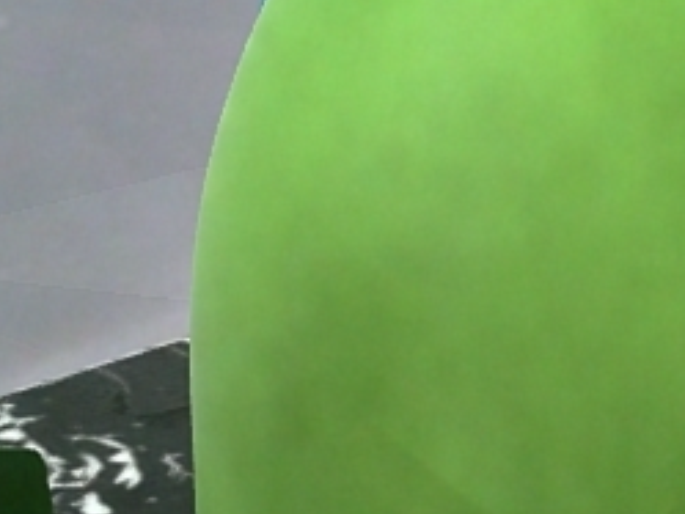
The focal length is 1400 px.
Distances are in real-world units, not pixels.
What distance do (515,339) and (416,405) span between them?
0.011 metres

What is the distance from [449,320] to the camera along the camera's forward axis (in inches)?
4.79

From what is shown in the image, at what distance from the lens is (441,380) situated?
12.3 centimetres

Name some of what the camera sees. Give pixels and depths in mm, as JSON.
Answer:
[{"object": "green wine glass", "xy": [609, 171], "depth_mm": 118}]

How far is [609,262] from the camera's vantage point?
0.388 feet

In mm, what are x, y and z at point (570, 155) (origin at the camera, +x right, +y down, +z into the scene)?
(19, -9, 118)

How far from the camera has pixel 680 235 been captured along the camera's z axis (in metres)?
0.119

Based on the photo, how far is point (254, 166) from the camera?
13.5cm

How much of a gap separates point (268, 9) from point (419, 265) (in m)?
0.035

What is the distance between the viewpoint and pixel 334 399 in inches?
5.08

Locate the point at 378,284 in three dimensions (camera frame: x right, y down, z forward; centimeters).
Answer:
(0.3, 0.2, 12.4)

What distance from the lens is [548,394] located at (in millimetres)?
121

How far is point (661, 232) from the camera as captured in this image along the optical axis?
118 mm
